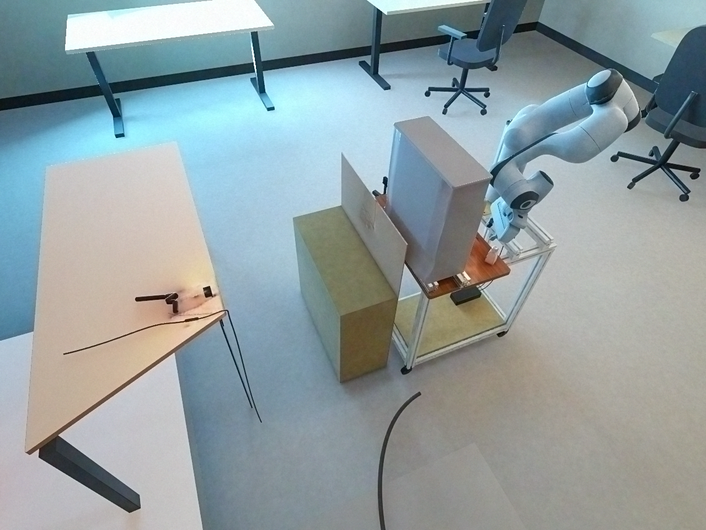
From the viewpoint of this photo, the grey washing machine at (447, 215) is 129cm away.
From the viewpoint of this photo, the olive green box at (359, 280) is 179cm away.
From the viewpoint of this photo, the spot at (445, 338) is 214cm away.
From the viewpoint of this photo, the spot at (407, 150) is 140cm away.
From the viewpoint of this photo, the spot at (330, 252) is 190cm away.
From the viewpoint of this photo, the spot at (351, 228) is 201cm away.
For the spot at (382, 356) versus the spot at (86, 472), closer to the camera is the spot at (86, 472).
